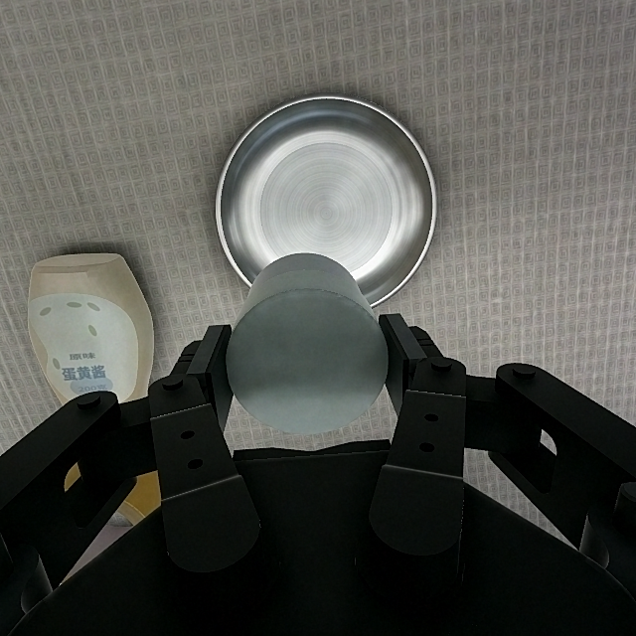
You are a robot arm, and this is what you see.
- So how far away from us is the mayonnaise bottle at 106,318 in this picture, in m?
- It's roughly 0.27 meters from the lens.
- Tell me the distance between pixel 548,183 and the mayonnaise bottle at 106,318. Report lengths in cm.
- Close to 29 centimeters.
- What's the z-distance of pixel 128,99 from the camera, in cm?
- Depth: 27 centimeters.
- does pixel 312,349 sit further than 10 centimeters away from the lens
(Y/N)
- Y
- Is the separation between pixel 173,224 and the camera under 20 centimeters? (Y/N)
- N
